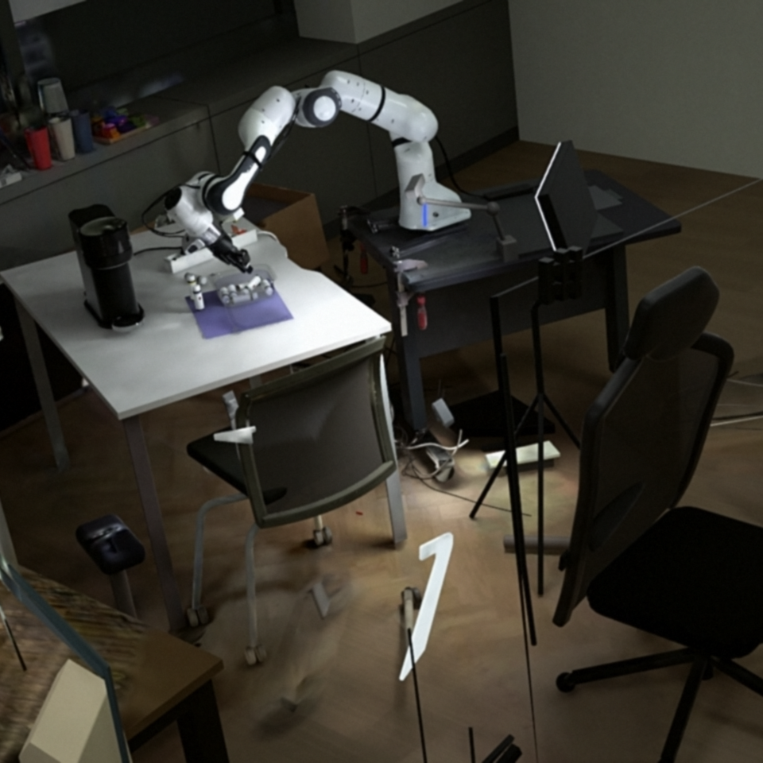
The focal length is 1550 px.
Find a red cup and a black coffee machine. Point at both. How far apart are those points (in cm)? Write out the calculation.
Red cup: at (42, 155), depth ≈ 562.5 cm
Black coffee machine: at (115, 296), depth ≈ 446.7 cm
Offset in the image plane ≈ 78.7 cm
Depth offset = 562.5 - 446.7 = 115.8 cm
Straight-line distance = √(offset in the image plane² + depth offset²) = √(78.7² + 115.8²) = 140.0 cm
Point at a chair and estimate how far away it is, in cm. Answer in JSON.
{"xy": [302, 437], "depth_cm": 410.5}
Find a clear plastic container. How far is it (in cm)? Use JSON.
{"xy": [250, 305], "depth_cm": 447.2}
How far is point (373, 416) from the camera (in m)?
4.25
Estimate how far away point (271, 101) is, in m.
4.41
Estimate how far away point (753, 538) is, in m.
3.85
